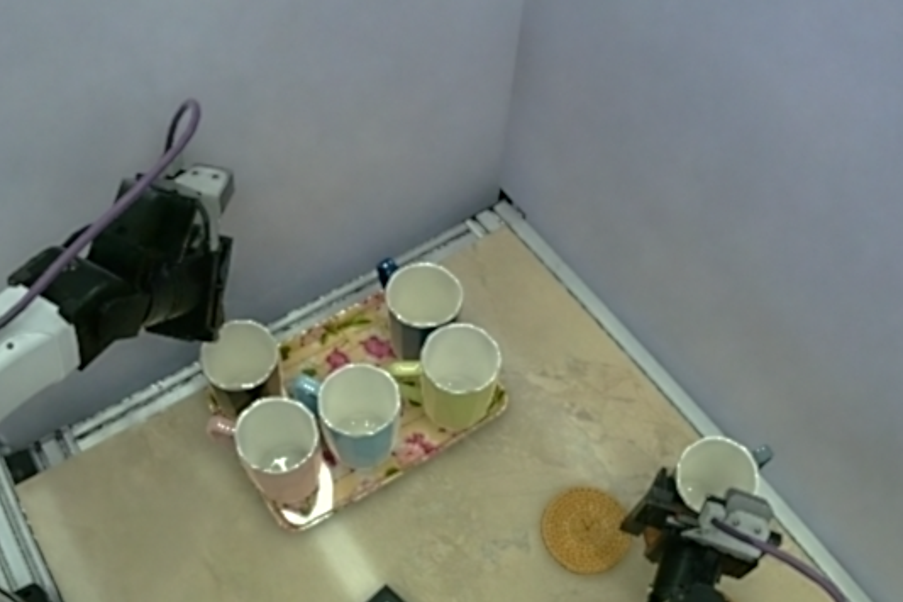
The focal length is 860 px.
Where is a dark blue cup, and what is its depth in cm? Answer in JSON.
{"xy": [410, 307], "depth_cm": 100.4}
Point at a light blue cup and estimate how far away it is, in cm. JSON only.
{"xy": [358, 406], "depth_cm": 93.2}
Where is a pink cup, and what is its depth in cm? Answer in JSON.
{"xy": [275, 468], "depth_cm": 90.9}
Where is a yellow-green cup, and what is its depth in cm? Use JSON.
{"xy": [446, 367], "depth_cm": 95.9}
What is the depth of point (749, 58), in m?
0.69
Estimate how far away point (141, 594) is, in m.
0.83
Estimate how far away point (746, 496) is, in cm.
65.5
